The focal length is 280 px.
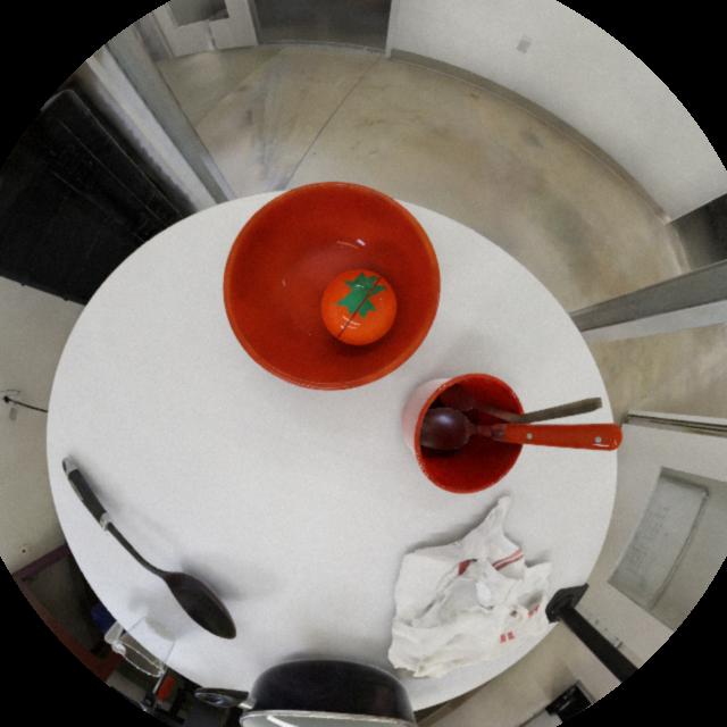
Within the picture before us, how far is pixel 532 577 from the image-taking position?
0.803ft

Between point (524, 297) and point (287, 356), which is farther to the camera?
point (524, 297)

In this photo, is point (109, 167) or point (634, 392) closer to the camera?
point (109, 167)

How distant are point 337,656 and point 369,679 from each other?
0.200 feet

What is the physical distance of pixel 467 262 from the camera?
0.888 ft

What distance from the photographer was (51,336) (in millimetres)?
690

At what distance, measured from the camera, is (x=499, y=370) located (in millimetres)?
267

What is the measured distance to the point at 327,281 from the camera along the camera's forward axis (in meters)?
0.244

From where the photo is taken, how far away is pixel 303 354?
227 mm

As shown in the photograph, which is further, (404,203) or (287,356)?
(404,203)

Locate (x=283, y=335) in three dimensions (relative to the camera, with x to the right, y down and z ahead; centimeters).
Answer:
(-6.7, -2.3, 23.0)

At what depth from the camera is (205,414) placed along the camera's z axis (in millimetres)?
253

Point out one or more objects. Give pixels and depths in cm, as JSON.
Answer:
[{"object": "metal spoon", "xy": [466, 403], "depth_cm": 22.8}, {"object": "white dish towel", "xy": [470, 616], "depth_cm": 23.1}, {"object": "toy tomato", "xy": [356, 294], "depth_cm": 20.0}, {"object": "red-handled utensil", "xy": [453, 424], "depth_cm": 23.9}, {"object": "black cooking pot", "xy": [303, 678], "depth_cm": 18.9}, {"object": "black cooking spoon", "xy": [202, 615], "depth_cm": 21.6}]

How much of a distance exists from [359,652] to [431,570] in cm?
19.1

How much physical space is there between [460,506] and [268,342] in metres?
0.246

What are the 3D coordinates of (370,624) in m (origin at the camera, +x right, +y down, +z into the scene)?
(0.009, 0.326, 0.248)

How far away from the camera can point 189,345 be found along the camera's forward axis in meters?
0.255

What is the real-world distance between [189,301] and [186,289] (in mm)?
15
